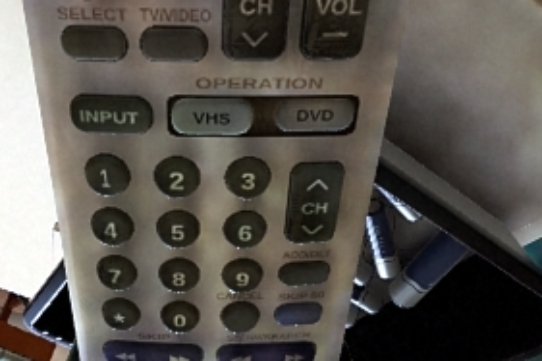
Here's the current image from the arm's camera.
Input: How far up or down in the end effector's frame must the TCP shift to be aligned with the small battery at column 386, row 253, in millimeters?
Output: down 33 millimeters
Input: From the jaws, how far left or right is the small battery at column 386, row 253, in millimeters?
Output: right 75 millimeters
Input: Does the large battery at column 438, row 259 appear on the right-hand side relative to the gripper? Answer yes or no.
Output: yes
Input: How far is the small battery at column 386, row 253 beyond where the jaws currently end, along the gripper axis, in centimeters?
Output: 8.9 centimeters
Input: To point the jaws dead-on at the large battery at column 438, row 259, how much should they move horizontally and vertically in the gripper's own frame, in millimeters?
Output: right 95 millimeters / down 32 millimeters
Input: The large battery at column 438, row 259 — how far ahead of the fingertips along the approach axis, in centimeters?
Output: 8.3 centimeters
